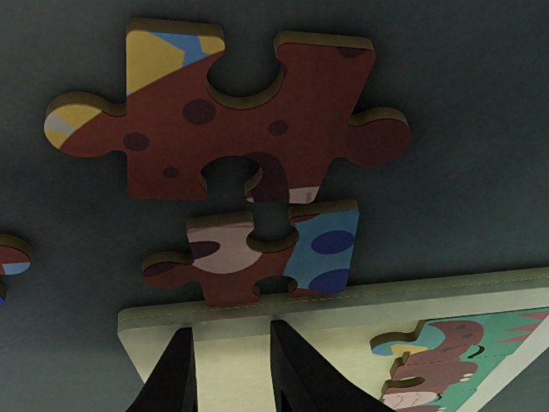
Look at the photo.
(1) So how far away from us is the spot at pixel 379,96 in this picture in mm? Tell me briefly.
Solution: About 77 mm from the camera.
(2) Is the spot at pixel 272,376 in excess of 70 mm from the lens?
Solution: Yes
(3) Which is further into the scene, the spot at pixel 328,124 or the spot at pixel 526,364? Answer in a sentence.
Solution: The spot at pixel 526,364 is farther.
